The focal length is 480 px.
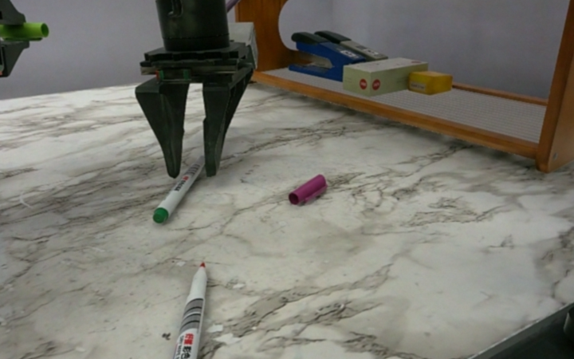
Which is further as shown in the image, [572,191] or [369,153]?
[369,153]

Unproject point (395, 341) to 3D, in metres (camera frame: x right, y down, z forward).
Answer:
(0.055, 0.082, 0.241)

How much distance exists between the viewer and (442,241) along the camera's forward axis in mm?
328

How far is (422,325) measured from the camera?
251mm

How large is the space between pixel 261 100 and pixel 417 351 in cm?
50.3

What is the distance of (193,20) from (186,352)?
26.2cm

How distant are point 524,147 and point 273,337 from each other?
1.021ft

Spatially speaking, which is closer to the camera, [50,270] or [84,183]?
[50,270]

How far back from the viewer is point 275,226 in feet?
1.142

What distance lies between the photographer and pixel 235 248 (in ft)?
1.056

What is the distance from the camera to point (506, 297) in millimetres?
272

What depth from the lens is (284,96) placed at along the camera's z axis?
705mm

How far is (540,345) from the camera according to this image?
9.22 inches

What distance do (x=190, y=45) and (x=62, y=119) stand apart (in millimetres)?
307

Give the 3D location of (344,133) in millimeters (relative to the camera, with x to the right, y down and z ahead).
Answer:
(66, -52, 542)

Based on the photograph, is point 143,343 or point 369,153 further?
point 369,153

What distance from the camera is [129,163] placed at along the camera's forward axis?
465 millimetres
